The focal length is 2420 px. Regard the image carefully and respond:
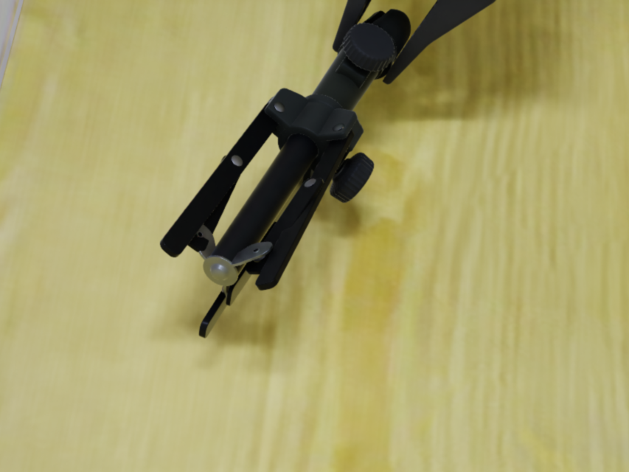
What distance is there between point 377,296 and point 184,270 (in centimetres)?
8.6

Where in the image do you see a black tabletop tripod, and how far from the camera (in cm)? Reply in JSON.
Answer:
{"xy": [306, 162], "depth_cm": 103.4}

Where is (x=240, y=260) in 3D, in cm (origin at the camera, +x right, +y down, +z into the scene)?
(-3.0, 1.0, 98.0)

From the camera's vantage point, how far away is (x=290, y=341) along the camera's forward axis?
3.376 ft

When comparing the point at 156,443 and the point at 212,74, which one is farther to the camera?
the point at 212,74

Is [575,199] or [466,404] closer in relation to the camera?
[466,404]

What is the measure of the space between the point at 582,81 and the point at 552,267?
0.411 feet

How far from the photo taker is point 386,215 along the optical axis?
108.3cm

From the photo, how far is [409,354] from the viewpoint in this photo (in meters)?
1.024

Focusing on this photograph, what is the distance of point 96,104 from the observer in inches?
44.71

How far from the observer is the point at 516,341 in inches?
40.53

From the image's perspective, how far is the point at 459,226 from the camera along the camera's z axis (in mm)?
1079

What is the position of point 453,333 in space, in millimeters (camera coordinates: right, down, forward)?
(59, 42, 1032)

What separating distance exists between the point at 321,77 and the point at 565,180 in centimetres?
13.1

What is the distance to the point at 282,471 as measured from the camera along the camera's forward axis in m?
0.978

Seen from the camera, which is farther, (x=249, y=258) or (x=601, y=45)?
(x=601, y=45)

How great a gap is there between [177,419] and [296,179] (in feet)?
0.374

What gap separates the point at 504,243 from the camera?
42.16 inches
